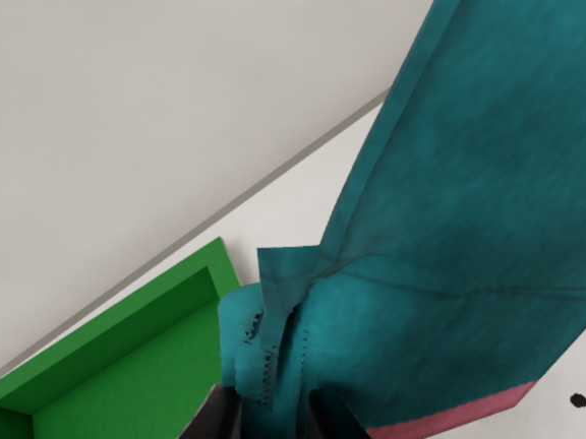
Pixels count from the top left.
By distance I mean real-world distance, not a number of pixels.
The distance separating the spot at (450,267) and the spot at (99,108) is roughly 41.9 centimetres.
The vector from the spot at (139,377) to the spot at (292,270) has a length of 49.2 centimetres.
The spot at (139,377) sits 53.9 centimetres from the camera.
